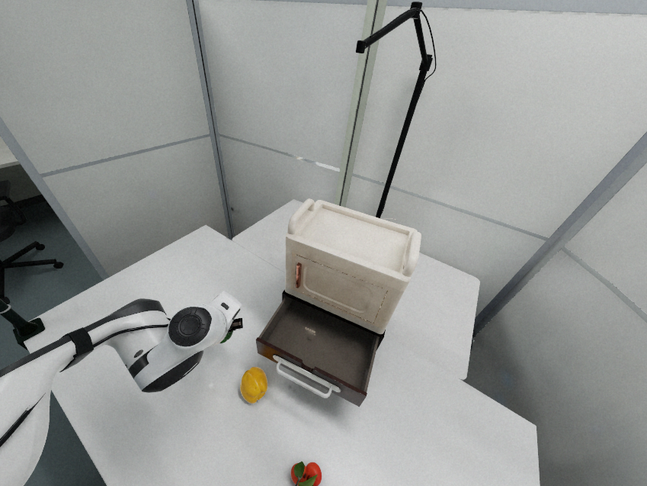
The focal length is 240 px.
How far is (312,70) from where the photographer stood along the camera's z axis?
114.6 centimetres

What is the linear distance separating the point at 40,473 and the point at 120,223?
1.22 meters

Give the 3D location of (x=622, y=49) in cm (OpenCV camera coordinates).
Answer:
(86.6, -56.9, 72.8)

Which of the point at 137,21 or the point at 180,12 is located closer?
the point at 137,21

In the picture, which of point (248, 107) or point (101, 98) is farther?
point (248, 107)

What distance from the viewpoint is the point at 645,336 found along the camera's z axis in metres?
0.80

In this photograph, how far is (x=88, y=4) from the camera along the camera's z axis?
0.90m

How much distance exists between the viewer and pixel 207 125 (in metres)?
1.57

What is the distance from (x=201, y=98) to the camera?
57.46 inches

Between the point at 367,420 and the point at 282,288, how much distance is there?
56.7 centimetres

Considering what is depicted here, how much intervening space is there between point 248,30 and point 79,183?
1175mm

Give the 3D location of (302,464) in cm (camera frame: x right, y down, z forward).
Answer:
(-6.0, 55.8, 63.5)

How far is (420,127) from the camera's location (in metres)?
1.08

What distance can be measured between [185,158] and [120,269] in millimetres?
859

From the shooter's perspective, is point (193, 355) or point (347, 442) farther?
point (347, 442)

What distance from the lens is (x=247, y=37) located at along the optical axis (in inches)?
46.51

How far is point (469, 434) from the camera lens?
779mm
